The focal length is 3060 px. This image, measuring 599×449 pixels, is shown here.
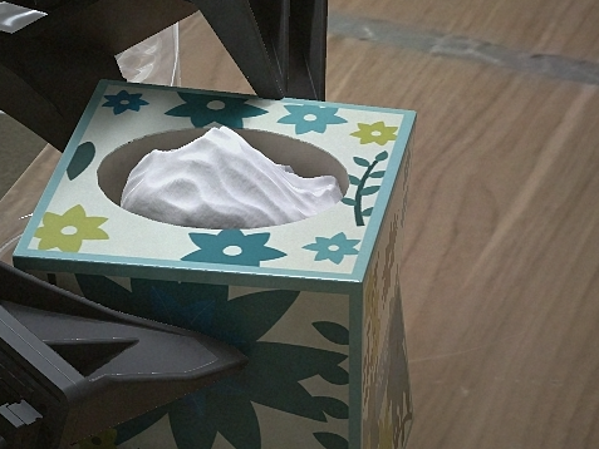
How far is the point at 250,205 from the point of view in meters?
0.97

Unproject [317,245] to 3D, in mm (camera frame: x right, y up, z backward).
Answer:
(5, -6, -948)

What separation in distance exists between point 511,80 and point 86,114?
1.398 ft

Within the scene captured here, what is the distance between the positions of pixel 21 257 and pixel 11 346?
0.06m

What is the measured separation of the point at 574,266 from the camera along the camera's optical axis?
50.61 inches

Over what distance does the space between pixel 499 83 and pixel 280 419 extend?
469 millimetres

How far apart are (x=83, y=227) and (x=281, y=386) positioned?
0.08 metres

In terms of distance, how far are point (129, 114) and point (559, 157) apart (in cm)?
37.8

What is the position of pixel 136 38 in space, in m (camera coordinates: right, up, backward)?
(-0.058, 0.067, -1.091)

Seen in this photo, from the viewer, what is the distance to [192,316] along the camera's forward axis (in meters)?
0.95

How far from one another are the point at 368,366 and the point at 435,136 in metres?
0.41

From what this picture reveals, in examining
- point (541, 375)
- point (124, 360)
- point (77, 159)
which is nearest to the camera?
point (124, 360)

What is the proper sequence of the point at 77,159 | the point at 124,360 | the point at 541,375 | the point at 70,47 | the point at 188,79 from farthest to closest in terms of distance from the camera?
the point at 188,79, the point at 541,375, the point at 70,47, the point at 77,159, the point at 124,360

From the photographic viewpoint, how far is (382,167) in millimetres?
990

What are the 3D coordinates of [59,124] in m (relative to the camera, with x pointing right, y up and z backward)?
(-0.082, 0.034, -1.046)

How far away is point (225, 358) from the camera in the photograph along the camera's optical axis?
94.3 centimetres

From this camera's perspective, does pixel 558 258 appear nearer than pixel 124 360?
No

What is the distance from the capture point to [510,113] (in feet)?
4.54

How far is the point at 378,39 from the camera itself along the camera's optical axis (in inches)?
56.67

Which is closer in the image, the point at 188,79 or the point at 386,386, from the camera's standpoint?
the point at 386,386

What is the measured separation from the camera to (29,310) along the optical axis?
933mm

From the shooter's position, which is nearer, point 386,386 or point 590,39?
point 386,386

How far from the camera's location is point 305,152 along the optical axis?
1007mm
